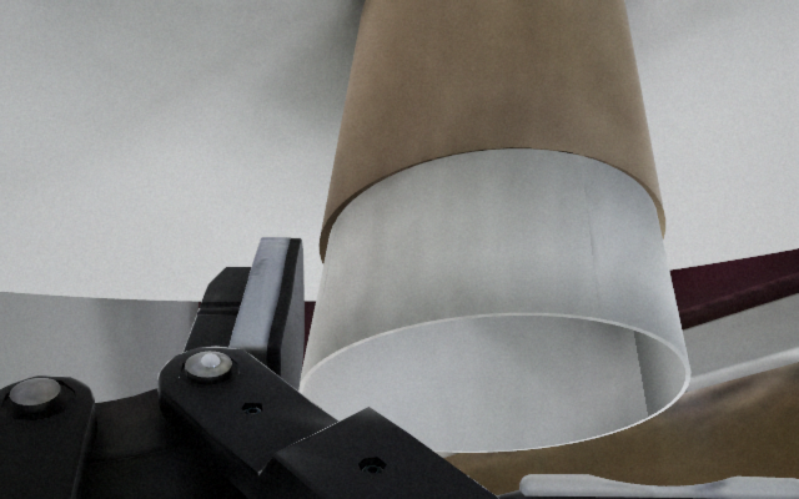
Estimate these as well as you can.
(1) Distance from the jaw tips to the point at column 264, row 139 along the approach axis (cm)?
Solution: 9.5 cm
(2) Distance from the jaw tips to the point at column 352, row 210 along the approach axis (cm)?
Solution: 1.0 cm
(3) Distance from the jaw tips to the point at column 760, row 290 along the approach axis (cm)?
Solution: 22.5 cm
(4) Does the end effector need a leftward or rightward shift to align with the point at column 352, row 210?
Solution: left
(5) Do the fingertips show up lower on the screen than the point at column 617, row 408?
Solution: no
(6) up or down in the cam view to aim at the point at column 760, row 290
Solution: down
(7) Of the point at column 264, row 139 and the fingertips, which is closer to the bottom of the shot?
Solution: the fingertips
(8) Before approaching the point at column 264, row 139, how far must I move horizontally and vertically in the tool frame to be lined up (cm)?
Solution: 6.3 cm to the left and 1.0 cm down
